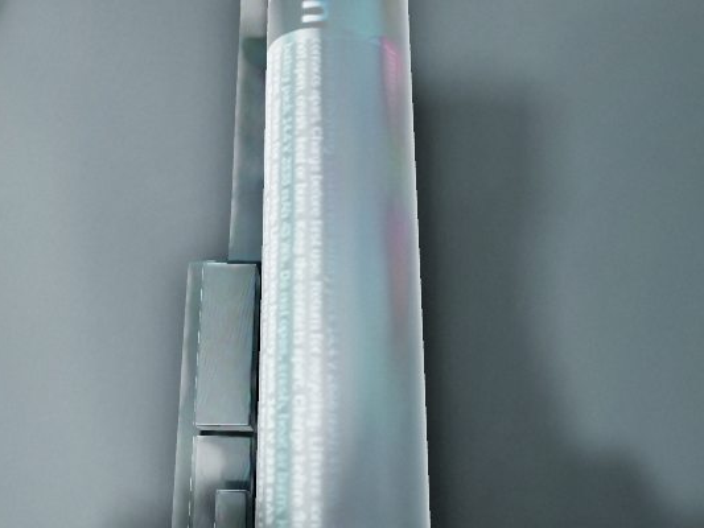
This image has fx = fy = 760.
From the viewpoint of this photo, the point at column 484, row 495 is one hundred twenty-four millimetres away.
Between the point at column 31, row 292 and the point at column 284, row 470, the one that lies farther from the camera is the point at column 31, row 292.
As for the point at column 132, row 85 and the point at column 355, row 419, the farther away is the point at column 132, row 85.
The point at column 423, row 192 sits one hundred thirty-nine millimetres from the camera.
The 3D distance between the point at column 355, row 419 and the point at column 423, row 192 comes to fifty-two millimetres.
